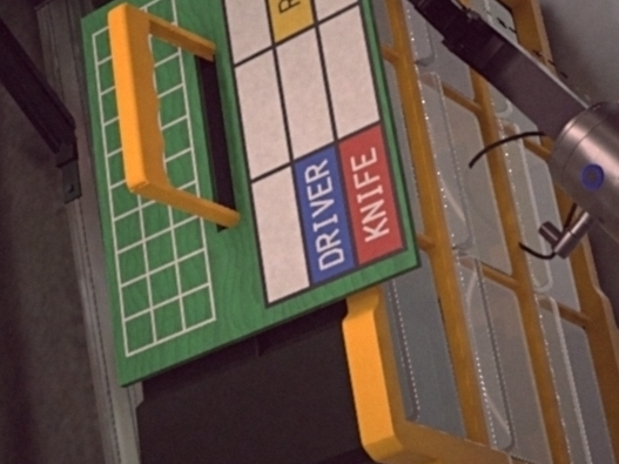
From where the picture was taken, the spot at 288,150 is about 840mm away.
From where the picture was taken, the spot at 612,106 is about 871mm away.
From where the picture was taken, the spot at 453,448 is about 807mm away.
From where the picture was taken, the spot at 187,351 is about 845mm away.
From where the picture was taken, the spot at 135,88 is about 819mm away.
From where the picture was taken, the spot at 607,397 is about 1022mm away.
